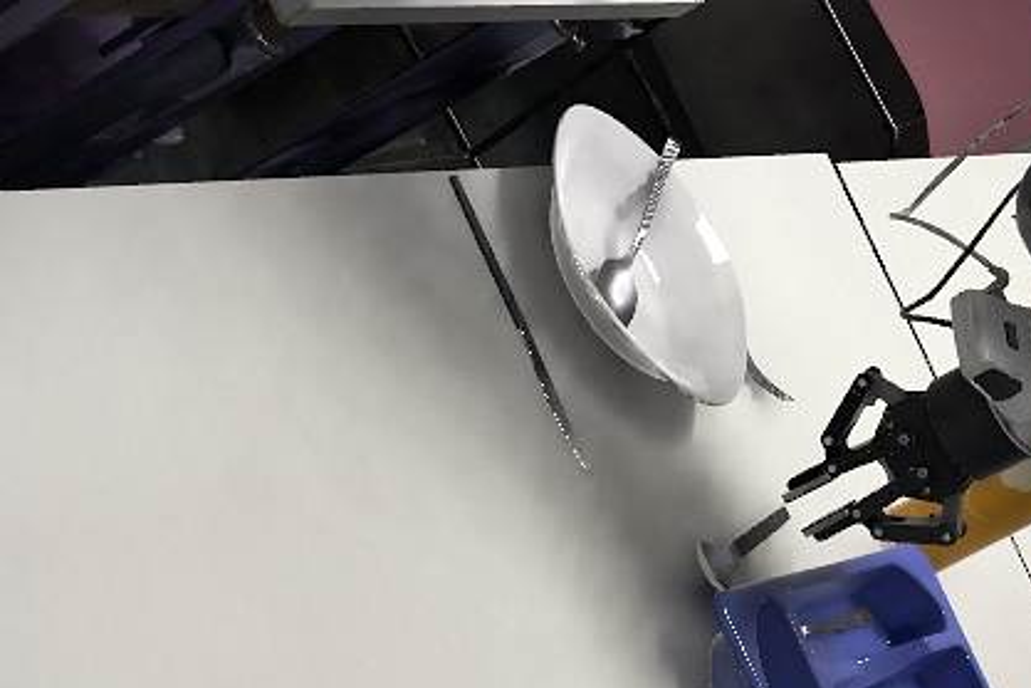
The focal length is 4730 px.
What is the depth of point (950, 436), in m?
3.08
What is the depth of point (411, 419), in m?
2.90
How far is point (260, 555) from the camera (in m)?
2.68
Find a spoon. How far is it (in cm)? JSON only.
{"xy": [745, 545], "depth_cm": 318.5}
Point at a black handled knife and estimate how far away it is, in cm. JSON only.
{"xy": [552, 404], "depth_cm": 305.9}
